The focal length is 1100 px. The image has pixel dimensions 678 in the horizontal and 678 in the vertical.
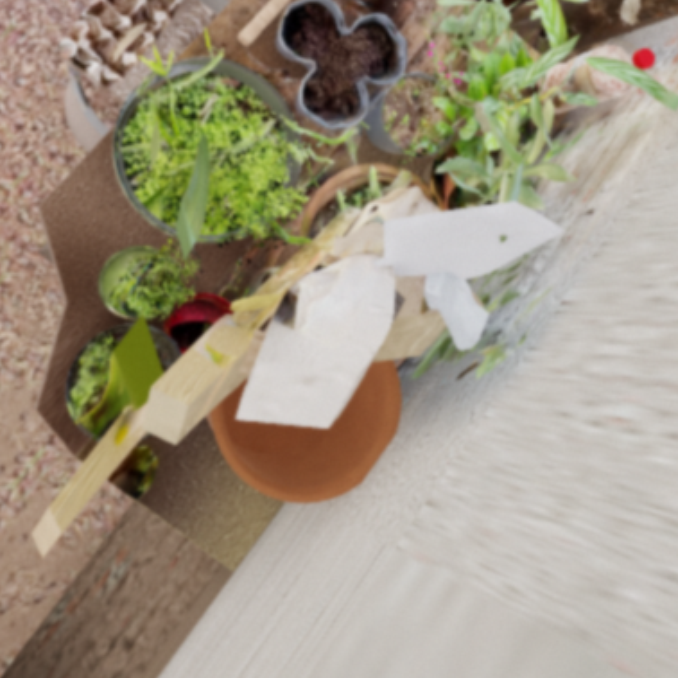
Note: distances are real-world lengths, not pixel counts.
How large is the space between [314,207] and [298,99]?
16.8cm

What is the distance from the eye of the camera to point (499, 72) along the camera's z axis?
166.0 cm

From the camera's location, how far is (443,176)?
5.658 feet

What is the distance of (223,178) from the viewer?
153.5 centimetres

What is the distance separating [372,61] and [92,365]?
62.7 centimetres

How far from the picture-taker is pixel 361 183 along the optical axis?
66.46 inches

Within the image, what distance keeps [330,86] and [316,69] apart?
36mm

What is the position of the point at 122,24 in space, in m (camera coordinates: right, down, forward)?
(-0.370, -0.540, 1.884)

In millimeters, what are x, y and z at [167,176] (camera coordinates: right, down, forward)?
(-238, -229, 1559)

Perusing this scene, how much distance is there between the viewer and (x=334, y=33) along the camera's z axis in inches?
66.09

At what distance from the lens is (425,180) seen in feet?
5.775

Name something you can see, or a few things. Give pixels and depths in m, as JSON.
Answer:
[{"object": "large pot", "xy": [243, 144], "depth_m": 1.582}, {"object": "small pot", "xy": [151, 280], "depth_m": 1.552}, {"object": "striped leaf plant", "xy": [546, 6], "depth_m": 1.550}]

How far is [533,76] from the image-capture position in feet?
5.111

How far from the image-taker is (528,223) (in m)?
1.316
